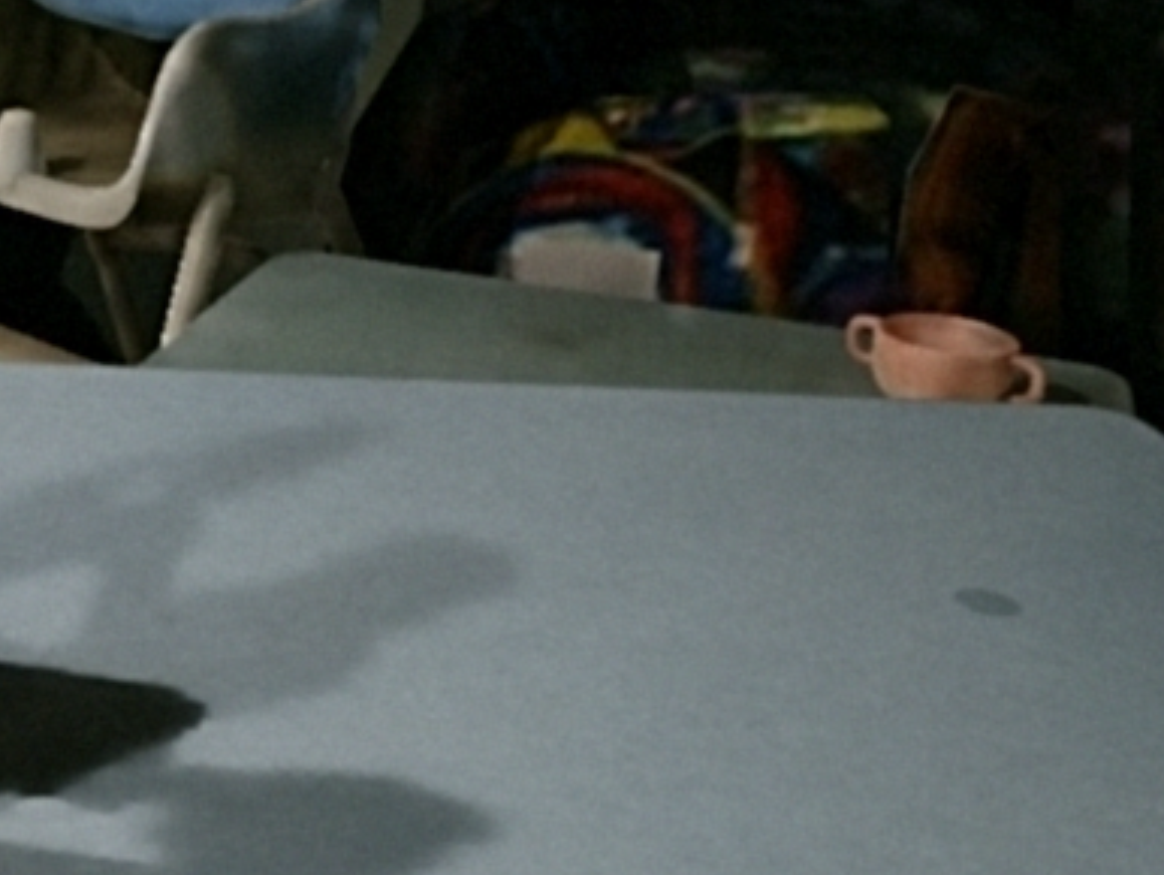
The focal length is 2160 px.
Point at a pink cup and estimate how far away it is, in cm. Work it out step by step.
Pixel: (939, 372)
Edge pixels: (850, 354), (1033, 361)
Apparent size = √((1033 − 850)² + (361 − 354)²) = 183 px
Physical size ≈ 14.5 cm
Depth = focal length × physical size / apparent size = 2160 × 14.5 / 183 = 171.1 cm
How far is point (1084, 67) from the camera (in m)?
2.171
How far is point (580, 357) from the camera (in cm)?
171.9
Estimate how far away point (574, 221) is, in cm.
210.8
